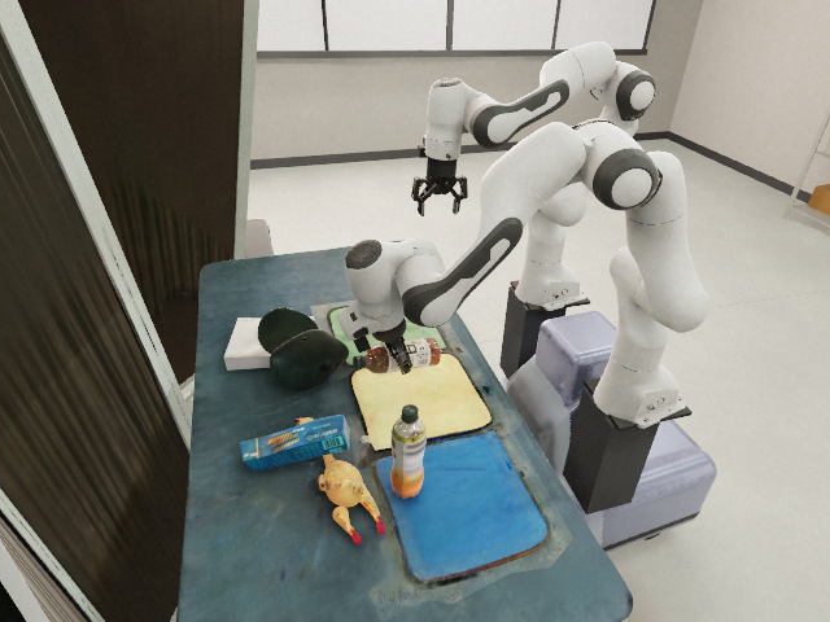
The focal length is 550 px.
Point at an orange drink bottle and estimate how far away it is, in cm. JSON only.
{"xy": [405, 434], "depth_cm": 98.1}
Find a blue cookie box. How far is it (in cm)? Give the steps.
Pixel: (310, 436)
Edges: (242, 455), (349, 430)
Size in the image = √((349 − 242)² + (455 − 430)²) = 110 px
Real size ≈ 21.4 cm
Depth = focal length × real size ÷ size in the image = 550 × 21.4 ÷ 110 = 107.0 cm
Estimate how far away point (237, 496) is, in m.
1.060
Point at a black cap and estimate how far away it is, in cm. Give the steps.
Pixel: (289, 347)
Edges: (259, 324), (329, 376)
Size in the image = √((329 − 259)² + (376 − 324)²) = 87 px
Real size ≈ 21.9 cm
Depth = focal length × real size ÷ size in the image = 550 × 21.9 ÷ 87 = 138.4 cm
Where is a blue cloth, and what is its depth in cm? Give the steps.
Pixel: (474, 525)
Edges: (393, 526), (527, 485)
Size in the image = √((527 − 393)² + (526 − 485)²) = 140 px
Real size ≈ 28.2 cm
Depth = focal length × real size ÷ size in the image = 550 × 28.2 ÷ 140 = 110.8 cm
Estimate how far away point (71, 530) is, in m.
1.096
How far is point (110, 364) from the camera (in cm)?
121.1
